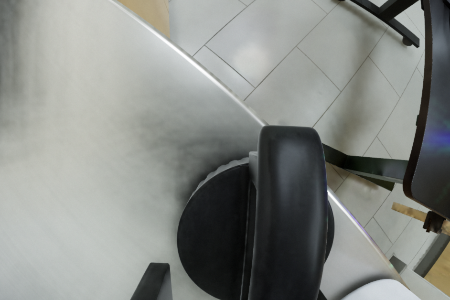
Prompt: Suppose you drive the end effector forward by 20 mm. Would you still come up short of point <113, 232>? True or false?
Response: true

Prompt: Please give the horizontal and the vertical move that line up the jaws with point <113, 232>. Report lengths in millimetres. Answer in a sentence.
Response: The sideways and vertical offset from the gripper's axis to point <113, 232> is 58 mm to the left and 4 mm up.

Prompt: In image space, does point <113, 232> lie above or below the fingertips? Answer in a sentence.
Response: Point <113, 232> appears above the fingertips in the photo.

